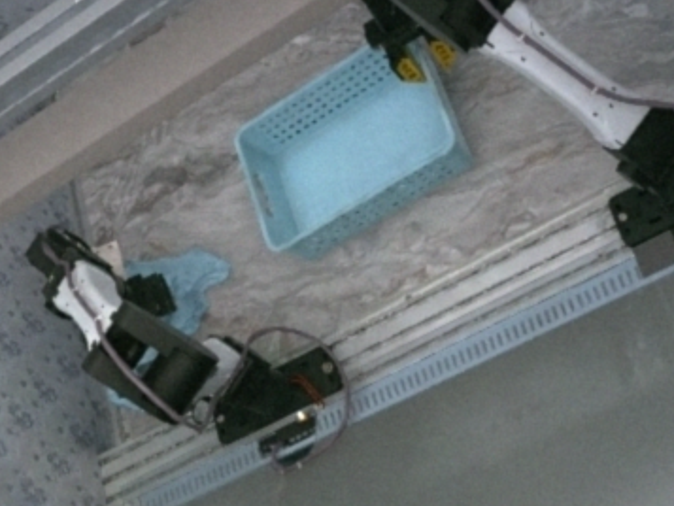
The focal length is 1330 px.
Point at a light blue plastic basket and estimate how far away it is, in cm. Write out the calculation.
Position in the image: (342, 153)
Opposite edges: (253, 203), (445, 90)
Span in pixels = √((445 − 253)² + (203 − 90)²) = 223 px
Real span ≈ 30.4 cm
Depth = focal length × real span ÷ span in pixels = 1330 × 30.4 ÷ 223 = 181.3 cm
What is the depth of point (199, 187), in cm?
199.8
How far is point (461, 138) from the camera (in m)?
1.739
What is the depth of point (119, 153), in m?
2.104
